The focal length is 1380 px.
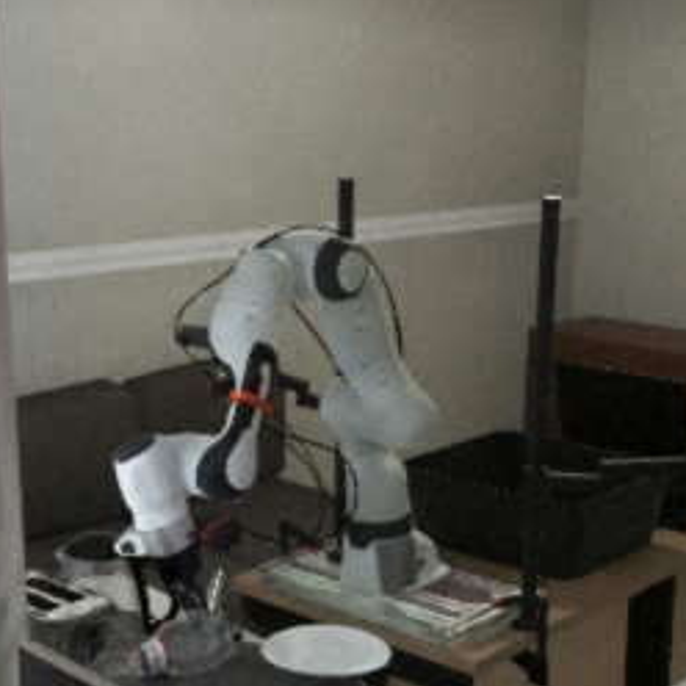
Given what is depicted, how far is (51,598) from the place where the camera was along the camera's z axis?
6.856ft

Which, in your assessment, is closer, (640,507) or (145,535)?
(145,535)

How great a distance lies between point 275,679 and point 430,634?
0.679 metres

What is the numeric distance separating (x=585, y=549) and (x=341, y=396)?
587 millimetres

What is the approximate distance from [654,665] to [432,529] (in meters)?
0.836

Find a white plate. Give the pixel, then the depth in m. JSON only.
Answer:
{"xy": [327, 654], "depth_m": 1.832}

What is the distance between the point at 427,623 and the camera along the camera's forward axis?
2.391 meters

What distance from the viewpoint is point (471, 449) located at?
3.091m

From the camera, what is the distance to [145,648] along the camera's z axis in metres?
1.736

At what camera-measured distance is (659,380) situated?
9.826 ft

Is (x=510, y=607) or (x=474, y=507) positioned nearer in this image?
(x=510, y=607)

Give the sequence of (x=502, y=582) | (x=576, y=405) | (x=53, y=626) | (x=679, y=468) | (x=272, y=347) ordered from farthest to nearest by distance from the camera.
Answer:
(x=576, y=405) → (x=502, y=582) → (x=679, y=468) → (x=272, y=347) → (x=53, y=626)

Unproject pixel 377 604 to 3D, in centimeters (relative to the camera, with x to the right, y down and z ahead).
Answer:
(6.4, 47.2, 247.2)

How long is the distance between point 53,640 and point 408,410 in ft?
2.455

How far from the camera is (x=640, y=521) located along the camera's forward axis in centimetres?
282.1

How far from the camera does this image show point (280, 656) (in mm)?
1813

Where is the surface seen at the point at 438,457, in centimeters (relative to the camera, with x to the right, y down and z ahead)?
(20.8, 25.0, 300.9)

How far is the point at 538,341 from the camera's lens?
2.360 m
